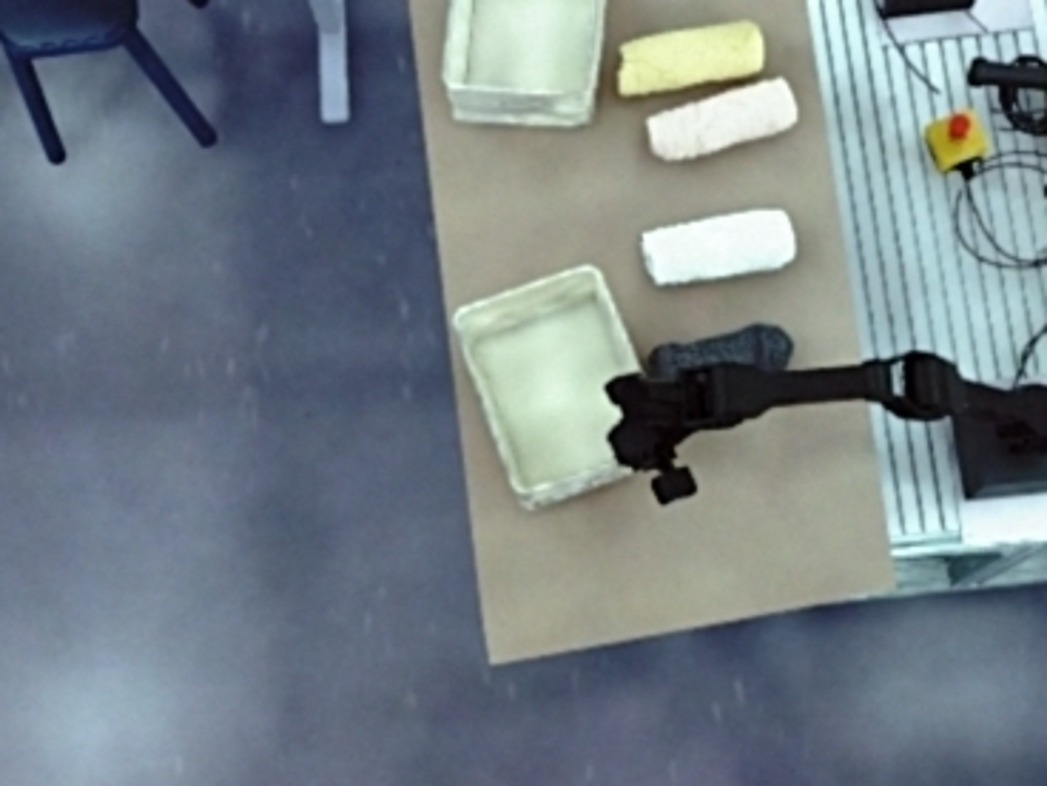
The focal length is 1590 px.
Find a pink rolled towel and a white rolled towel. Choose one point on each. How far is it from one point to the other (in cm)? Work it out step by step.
Pink rolled towel: pixel (729, 109), depth ≈ 237.6 cm
White rolled towel: pixel (709, 243), depth ≈ 232.8 cm
Gap across the image ≈ 20.8 cm
Depth gap = 237.6 - 232.8 = 4.8 cm
Distance = sqrt(gap across the image^2 + depth gap^2) = sqrt(20.8^2 + 4.8^2) = 21.3 cm
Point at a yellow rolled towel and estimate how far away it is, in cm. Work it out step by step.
Pixel: (704, 46)
Edges: (623, 68), (762, 45)
Span in the image = sqrt((762 - 623)^2 + (68 - 45)^2) = 141 px
Actual span ≈ 21.0 cm
Depth = focal length * actual span / span in the image = 1590 * 21.0 / 141 = 236.8 cm
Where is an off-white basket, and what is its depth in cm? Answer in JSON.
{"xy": [519, 32], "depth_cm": 250.7}
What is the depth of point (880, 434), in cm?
247.1
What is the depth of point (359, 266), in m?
3.403
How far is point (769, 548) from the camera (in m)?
2.302
